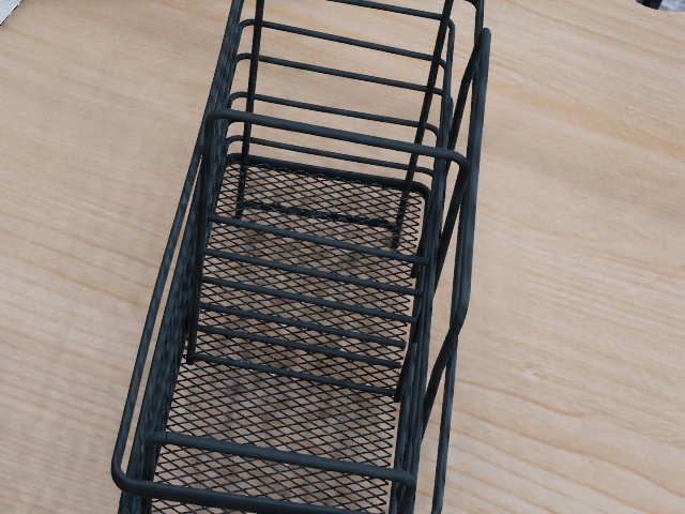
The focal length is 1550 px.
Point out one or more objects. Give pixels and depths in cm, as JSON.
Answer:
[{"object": "black wire cutlery basket", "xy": [427, 266], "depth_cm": 45.9}]

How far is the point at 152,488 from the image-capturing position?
368mm

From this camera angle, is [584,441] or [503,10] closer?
[584,441]

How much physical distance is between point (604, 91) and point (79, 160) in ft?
0.745

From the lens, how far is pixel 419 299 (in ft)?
1.638

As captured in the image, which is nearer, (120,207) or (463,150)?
(120,207)

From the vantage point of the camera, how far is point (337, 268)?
23.06 inches

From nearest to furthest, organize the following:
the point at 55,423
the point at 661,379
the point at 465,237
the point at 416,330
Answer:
the point at 465,237 → the point at 416,330 → the point at 55,423 → the point at 661,379

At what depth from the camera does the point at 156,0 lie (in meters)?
0.668

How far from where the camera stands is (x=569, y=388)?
56.3cm

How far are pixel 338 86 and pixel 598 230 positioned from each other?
0.125m

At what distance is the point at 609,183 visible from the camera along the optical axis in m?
0.632

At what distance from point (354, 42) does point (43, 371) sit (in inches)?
6.18

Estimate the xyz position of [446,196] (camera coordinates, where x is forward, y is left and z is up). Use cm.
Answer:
(61.6, -4.2, 2.4)

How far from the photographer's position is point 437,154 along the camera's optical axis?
0.421 meters

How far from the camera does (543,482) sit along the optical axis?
0.536 m

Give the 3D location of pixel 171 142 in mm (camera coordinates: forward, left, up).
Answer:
(616, 68, 45)

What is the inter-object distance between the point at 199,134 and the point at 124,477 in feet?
0.378
